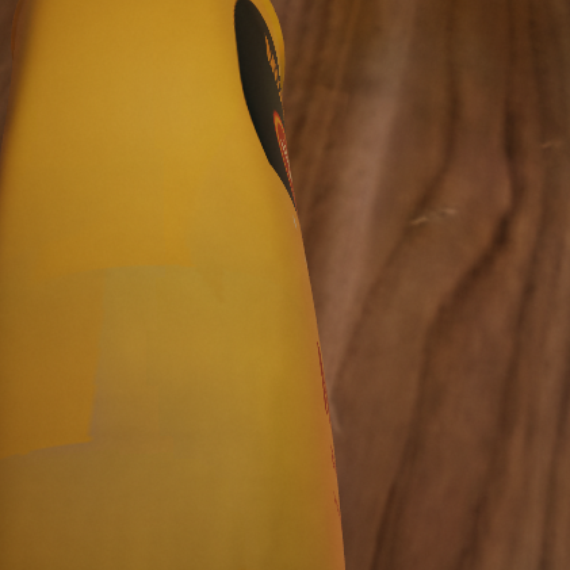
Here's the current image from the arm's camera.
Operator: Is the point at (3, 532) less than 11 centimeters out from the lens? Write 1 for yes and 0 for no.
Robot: 0
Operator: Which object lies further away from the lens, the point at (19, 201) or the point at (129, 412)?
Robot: The point at (19, 201).
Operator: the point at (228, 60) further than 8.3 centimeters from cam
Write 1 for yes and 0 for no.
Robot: 1
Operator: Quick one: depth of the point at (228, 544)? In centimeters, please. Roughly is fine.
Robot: Approx. 14 centimeters.
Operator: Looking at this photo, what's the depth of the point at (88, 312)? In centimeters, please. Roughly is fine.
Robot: Approx. 16 centimeters.
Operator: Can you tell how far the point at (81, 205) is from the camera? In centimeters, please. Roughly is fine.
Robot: Approx. 18 centimeters.
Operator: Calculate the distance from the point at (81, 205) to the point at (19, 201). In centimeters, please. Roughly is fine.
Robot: Approx. 1 centimeter.
